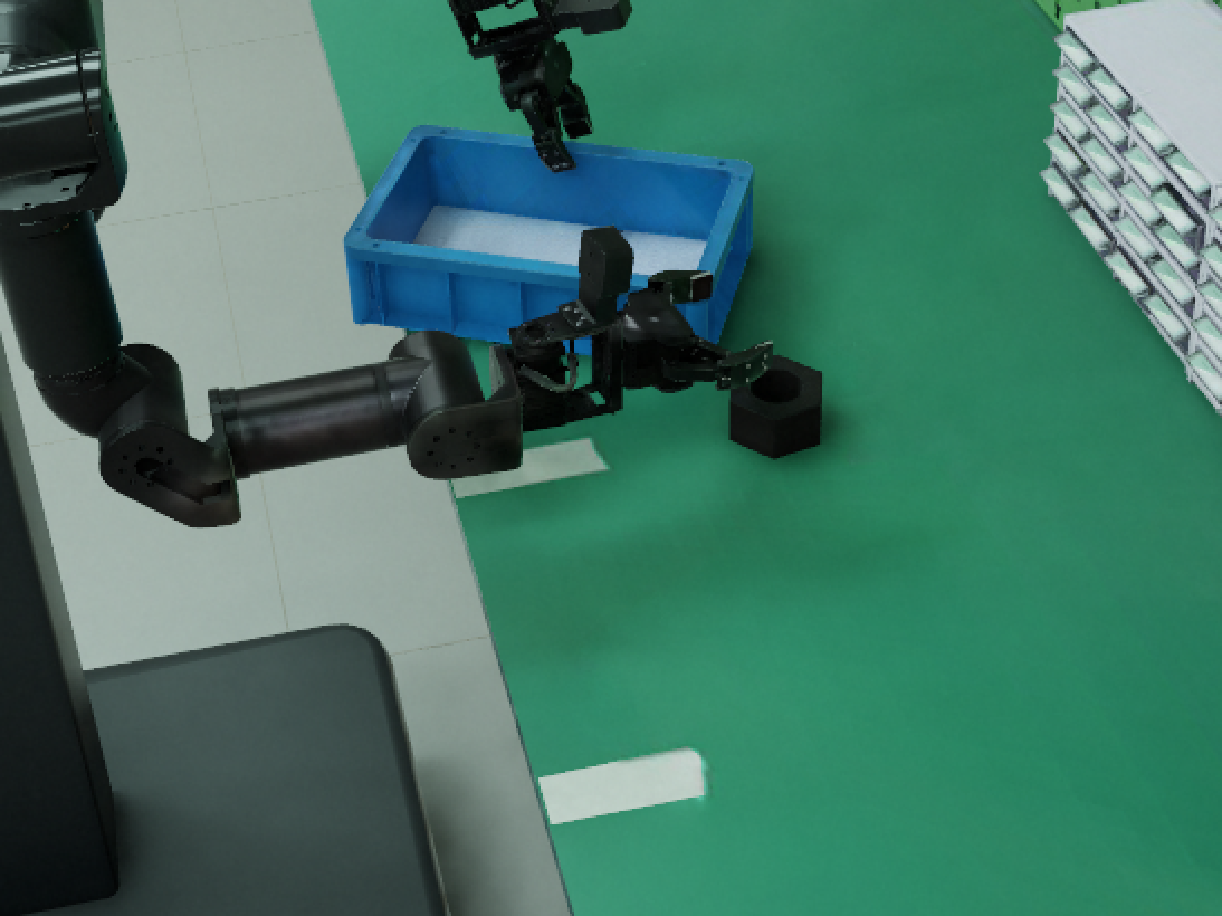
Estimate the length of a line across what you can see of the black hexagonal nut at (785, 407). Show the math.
Real span ≈ 8.7 cm
Endpoints: (728, 407), (822, 407)
Span in the image = 822 - 728 = 94 px
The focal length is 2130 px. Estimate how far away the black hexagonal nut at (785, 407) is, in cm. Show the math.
Depth = focal length × real span / span in the image = 2130 × 8.7 / 94 = 197.1 cm
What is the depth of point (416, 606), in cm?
308.1
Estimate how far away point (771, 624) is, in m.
1.84
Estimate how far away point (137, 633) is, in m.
3.08
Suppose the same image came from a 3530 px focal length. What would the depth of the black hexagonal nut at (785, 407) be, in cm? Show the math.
Depth = focal length × real span / span in the image = 3530 × 8.7 / 94 = 326.7 cm
